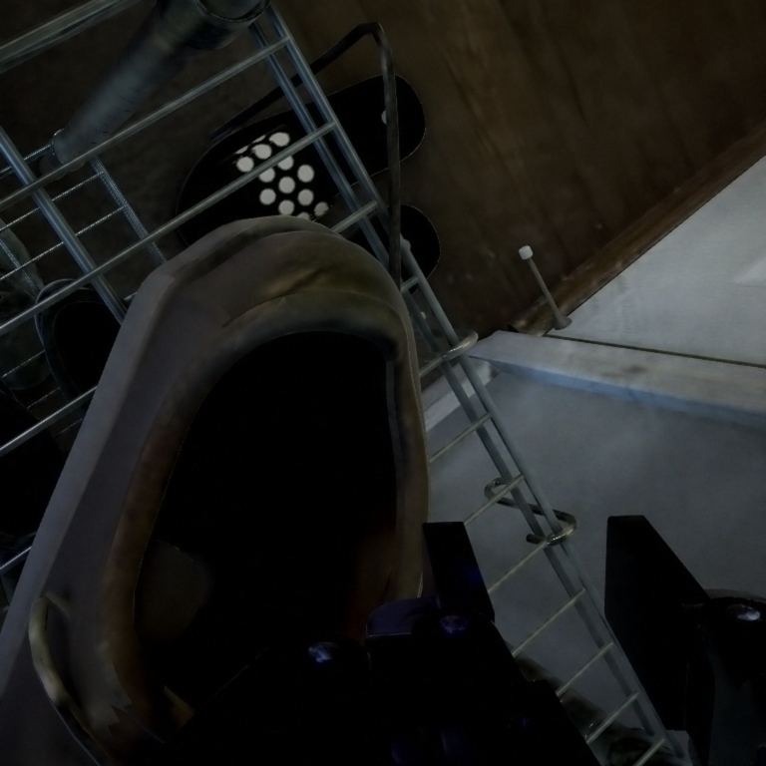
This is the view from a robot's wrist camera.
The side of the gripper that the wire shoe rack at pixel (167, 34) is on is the left.
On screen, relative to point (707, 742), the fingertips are higher.
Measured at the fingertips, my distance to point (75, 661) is 10.3 cm.
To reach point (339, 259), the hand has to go left.
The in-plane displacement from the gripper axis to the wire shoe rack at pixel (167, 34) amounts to 9.8 cm to the left and 12.3 cm up.
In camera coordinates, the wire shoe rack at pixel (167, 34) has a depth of 30.5 cm.
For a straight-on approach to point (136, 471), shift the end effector 8.4 cm to the left and 1.0 cm up.
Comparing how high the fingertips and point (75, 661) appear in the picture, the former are higher.
